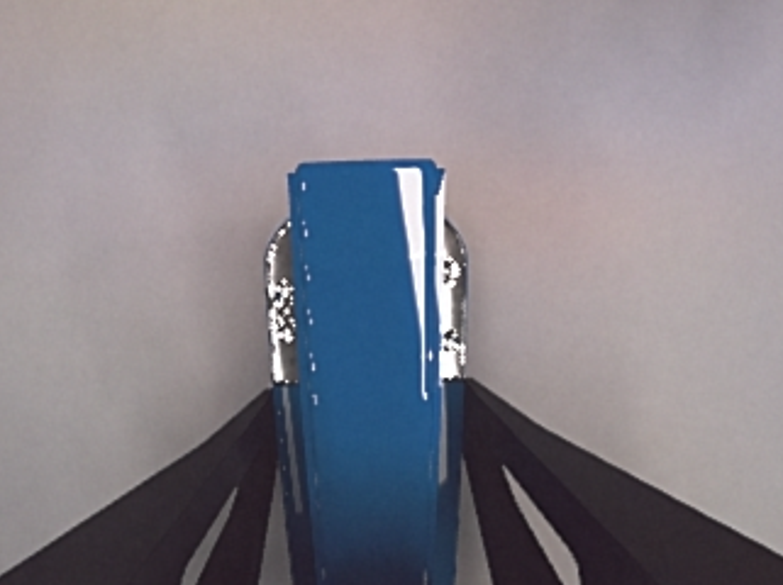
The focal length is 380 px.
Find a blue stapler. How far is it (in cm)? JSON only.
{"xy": [386, 242], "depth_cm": 6.0}
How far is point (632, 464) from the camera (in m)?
0.13
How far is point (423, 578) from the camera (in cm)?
7.6
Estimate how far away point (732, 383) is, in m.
0.13
